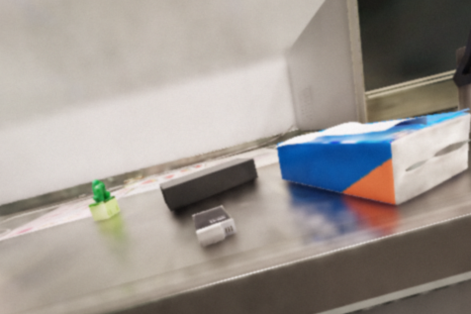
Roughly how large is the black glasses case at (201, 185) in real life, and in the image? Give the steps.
Real size ≈ 15.4 cm
Edge pixels: (164, 198), (256, 167)
Size in the image = √((256 − 164)² + (198 − 167)²) = 97 px
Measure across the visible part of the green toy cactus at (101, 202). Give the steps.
Real size ≈ 6.5 cm
Edge pixels: (93, 181), (108, 217)
Size in the image = √((108 − 93)² + (217 − 181)²) = 39 px
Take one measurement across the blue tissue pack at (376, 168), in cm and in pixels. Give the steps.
Real size ≈ 6.5 cm
Edge pixels: (371, 123), (380, 202)
Size in the image = √((380 − 371)² + (202 − 123)²) = 80 px
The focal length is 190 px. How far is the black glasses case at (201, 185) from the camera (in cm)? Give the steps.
Depth = focal length × real size / size in the image = 190 × 15.4 / 97 = 30.2 cm
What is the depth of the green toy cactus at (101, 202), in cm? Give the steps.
Depth = focal length × real size / size in the image = 190 × 6.5 / 39 = 31.7 cm
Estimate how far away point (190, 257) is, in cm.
14.6
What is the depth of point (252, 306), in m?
0.115
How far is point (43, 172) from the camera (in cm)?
67.1
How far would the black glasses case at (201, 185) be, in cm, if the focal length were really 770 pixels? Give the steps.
Depth = focal length × real size / size in the image = 770 × 15.4 / 97 = 122.2 cm
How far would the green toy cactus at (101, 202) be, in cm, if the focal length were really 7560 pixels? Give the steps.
Depth = focal length × real size / size in the image = 7560 × 6.5 / 39 = 1260.0 cm
